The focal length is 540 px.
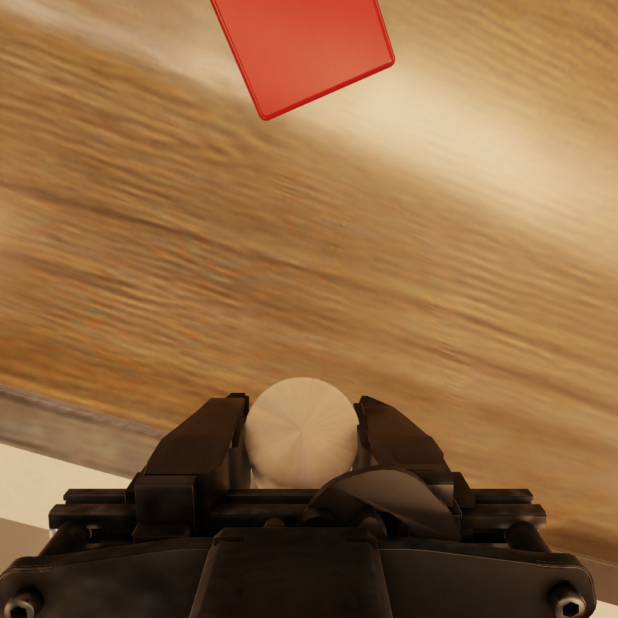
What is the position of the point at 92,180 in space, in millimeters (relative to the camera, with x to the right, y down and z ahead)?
(-95, -57, 236)

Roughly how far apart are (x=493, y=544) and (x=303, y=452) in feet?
0.151

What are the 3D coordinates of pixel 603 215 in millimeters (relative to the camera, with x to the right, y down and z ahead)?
(136, -43, 247)

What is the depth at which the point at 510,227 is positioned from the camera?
249mm

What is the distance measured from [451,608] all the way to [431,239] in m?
0.183

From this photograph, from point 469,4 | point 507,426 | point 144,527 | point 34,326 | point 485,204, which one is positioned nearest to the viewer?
point 144,527

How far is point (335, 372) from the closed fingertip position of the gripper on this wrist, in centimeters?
12.6

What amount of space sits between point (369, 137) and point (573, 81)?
8.7 centimetres

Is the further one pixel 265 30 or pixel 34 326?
pixel 34 326

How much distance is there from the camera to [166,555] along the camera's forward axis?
3.55 inches

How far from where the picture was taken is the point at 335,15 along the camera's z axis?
0.106 m

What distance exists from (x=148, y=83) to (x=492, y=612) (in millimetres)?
216

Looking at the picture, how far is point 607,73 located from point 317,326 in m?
0.166

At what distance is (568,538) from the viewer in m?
0.334

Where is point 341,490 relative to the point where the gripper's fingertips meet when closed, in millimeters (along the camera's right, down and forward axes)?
(8, -4, -58)

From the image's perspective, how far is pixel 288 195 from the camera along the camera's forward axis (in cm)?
24.1

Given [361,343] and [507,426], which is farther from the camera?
[507,426]

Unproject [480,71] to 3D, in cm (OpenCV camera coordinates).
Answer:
(7.0, -9.7, 22.1)

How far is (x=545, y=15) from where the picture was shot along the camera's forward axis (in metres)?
0.213

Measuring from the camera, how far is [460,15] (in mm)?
212

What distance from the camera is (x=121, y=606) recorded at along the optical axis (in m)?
0.092

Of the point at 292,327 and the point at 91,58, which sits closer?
the point at 91,58

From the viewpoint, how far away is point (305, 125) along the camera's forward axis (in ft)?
0.749

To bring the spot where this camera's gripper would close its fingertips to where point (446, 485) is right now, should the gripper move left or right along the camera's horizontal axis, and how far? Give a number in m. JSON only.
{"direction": "right", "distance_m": 0.028}

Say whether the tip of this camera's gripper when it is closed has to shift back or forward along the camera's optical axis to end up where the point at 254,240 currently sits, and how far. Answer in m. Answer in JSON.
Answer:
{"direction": "forward", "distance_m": 0.094}

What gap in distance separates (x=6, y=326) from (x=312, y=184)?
0.166 meters

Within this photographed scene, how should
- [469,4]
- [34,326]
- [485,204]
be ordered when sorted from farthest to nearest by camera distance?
[34,326] > [485,204] > [469,4]
